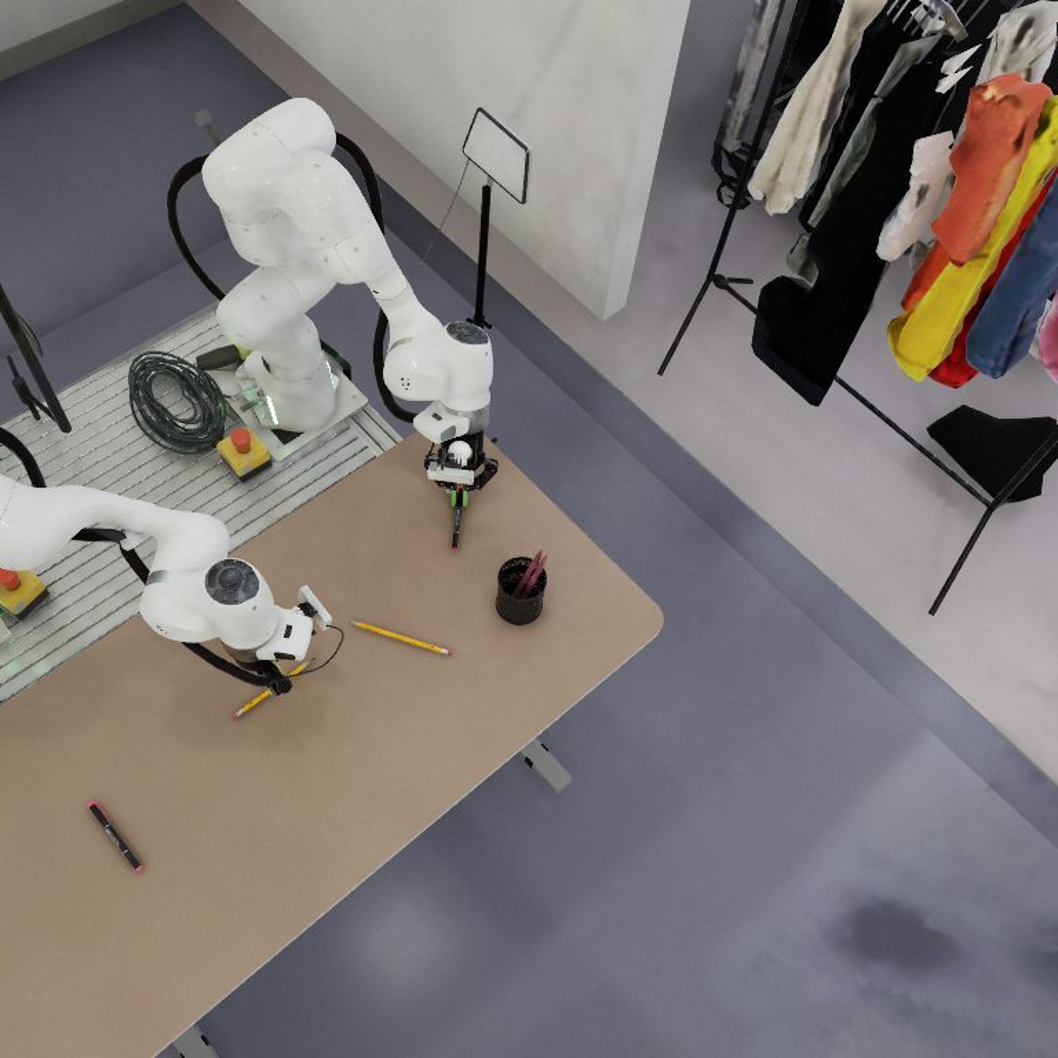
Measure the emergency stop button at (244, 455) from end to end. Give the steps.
Real span ~ 8.5 cm
Endpoints: (228, 469), (261, 442)
Span in pixels = sqrt((261 - 228)**2 + (469 - 442)**2) = 43 px
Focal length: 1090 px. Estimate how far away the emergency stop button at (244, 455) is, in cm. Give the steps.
Distance = focal length * real span / span in pixels = 1090 * 8.5 / 43 = 215.5 cm
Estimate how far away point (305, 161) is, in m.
1.61
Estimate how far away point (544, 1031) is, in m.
2.39
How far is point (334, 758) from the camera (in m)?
1.76
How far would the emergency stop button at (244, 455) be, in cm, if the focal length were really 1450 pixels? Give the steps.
Distance = focal length * real span / span in pixels = 1450 * 8.5 / 43 = 286.6 cm
